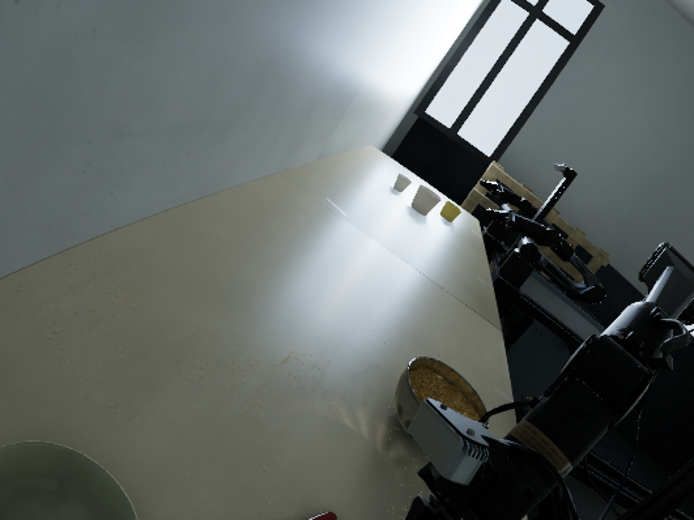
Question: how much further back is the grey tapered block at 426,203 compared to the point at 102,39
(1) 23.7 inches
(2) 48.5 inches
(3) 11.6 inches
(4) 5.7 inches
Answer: 2

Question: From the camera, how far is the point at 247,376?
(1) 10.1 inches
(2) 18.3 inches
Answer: 2

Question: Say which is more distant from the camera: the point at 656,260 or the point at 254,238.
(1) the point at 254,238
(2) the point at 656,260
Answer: 1

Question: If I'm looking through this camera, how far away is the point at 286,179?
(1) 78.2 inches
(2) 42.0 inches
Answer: 2

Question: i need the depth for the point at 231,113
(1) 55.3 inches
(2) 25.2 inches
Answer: 2

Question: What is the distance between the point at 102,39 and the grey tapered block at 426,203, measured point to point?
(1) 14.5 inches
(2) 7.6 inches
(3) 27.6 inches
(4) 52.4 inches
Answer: 4

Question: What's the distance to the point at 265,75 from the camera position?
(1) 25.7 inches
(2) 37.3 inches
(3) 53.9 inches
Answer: 1

